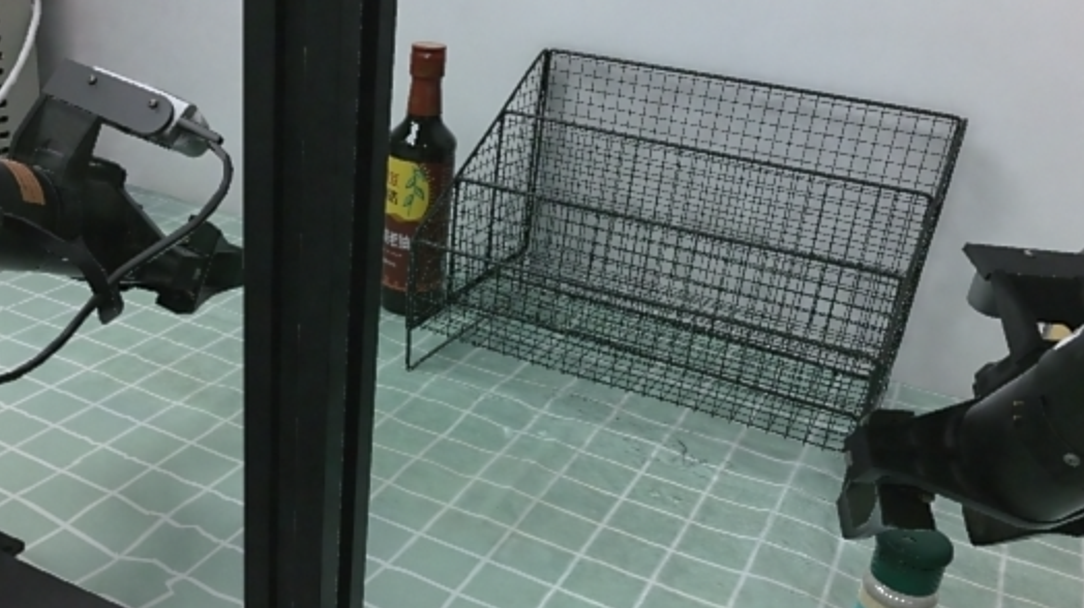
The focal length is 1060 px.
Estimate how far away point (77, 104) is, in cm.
56.2
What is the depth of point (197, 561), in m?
0.640
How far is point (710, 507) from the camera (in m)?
0.730
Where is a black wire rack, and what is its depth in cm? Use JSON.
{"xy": [874, 377], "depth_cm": 68.6}
